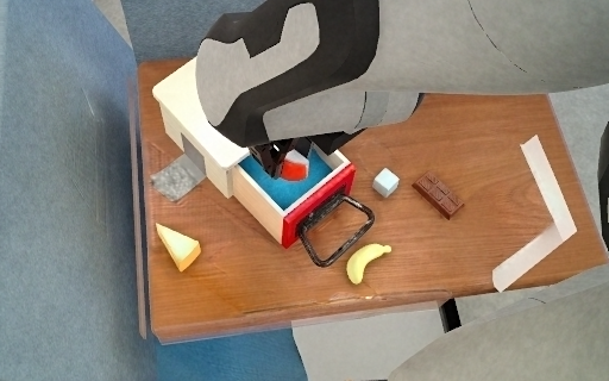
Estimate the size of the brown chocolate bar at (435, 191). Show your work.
True span ≈ 6.8 cm
Endpoints: (419, 177), (457, 212)
Span in the image = √((457 − 419)² + (212 − 177)²) = 52 px
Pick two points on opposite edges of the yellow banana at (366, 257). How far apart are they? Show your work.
True span ≈ 5.7 cm
Endpoints: (348, 276), (379, 244)
Span in the image = √((379 − 348)² + (276 − 244)²) = 45 px
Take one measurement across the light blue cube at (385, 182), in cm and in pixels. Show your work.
True span ≈ 3.1 cm
Endpoints: (377, 191), (393, 175)
Span in the image = √((393 − 377)² + (191 − 175)²) = 23 px
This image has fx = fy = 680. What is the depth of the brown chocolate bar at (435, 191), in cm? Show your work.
Distance = focal length × true span ÷ span in the image = 680 × 6.8 ÷ 52 = 88.9 cm
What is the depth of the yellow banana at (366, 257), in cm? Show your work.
Distance = focal length × true span ÷ span in the image = 680 × 5.7 ÷ 45 = 86.1 cm
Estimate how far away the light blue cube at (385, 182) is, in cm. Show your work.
Distance = focal length × true span ÷ span in the image = 680 × 3.1 ÷ 23 = 91.7 cm
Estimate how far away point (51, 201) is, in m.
0.815
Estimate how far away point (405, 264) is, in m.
0.875
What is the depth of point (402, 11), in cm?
31.2
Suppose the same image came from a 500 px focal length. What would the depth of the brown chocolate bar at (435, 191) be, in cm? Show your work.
Distance = focal length × true span ÷ span in the image = 500 × 6.8 ÷ 52 = 65.4 cm
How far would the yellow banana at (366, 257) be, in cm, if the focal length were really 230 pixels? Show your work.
Distance = focal length × true span ÷ span in the image = 230 × 5.7 ÷ 45 = 29.1 cm
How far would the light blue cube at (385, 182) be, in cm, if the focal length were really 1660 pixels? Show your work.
Distance = focal length × true span ÷ span in the image = 1660 × 3.1 ÷ 23 = 223.7 cm
